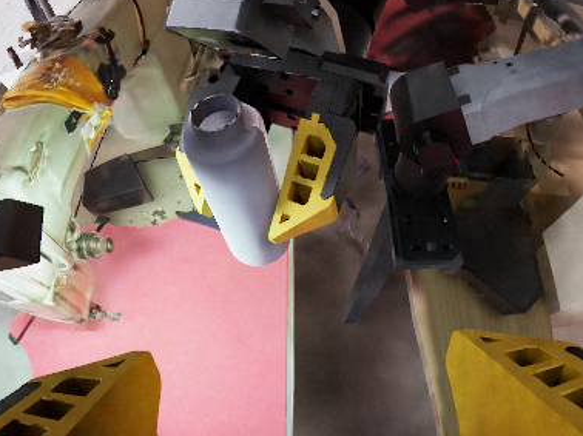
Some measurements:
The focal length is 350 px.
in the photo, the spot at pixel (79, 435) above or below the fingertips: below
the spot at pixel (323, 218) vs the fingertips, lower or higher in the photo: higher
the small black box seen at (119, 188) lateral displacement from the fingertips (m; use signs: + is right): -0.20
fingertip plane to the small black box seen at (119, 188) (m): 0.30
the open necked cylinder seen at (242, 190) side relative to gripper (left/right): left
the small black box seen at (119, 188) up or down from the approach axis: down
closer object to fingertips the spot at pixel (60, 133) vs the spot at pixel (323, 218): spot at pixel (323, 218)
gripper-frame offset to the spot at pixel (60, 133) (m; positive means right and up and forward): [-0.17, 0.05, 0.16]
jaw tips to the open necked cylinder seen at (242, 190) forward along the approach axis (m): 0.07
